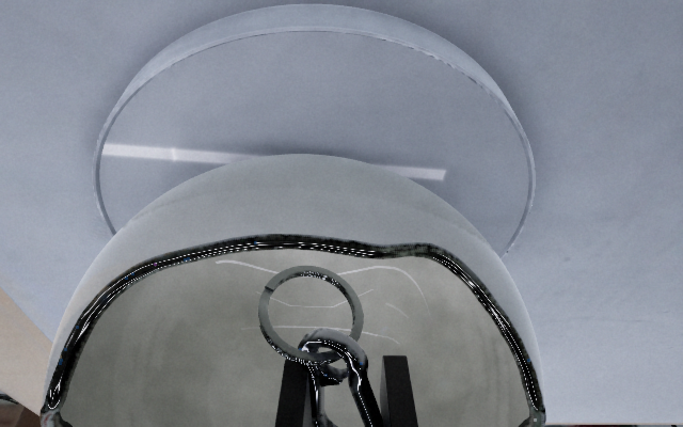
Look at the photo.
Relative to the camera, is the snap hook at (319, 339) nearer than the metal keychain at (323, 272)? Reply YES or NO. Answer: YES
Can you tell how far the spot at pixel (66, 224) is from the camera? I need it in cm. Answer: about 18.1 cm
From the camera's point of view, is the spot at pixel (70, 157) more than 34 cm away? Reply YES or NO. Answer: NO
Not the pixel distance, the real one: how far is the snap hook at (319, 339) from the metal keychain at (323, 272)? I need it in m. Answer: about 0.024 m
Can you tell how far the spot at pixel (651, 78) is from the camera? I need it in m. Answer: about 0.133 m
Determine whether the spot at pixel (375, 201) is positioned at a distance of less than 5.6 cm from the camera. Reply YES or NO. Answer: NO
